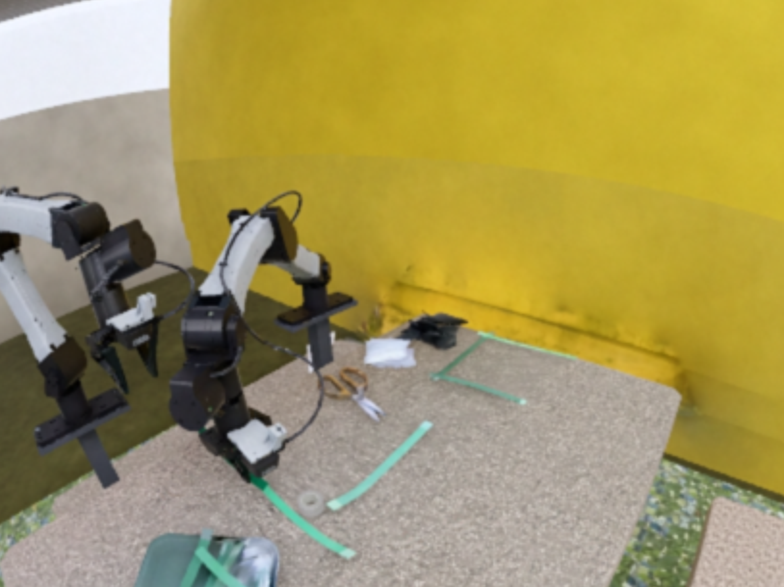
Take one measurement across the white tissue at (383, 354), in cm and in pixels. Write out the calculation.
Physical size ~ 11.7 cm
Endpoints: (365, 354), (414, 354)
Size in pixels = 414 - 365 = 49 px
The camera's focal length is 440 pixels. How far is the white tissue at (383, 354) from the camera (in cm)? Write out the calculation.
Depth = focal length * physical size / size in pixels = 440 * 11.7 / 49 = 105.1 cm
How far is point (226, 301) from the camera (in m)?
0.530
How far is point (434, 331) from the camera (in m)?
1.133
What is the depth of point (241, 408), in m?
0.574
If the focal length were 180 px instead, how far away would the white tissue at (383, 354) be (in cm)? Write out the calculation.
Depth = focal length * physical size / size in pixels = 180 * 11.7 / 49 = 43.0 cm
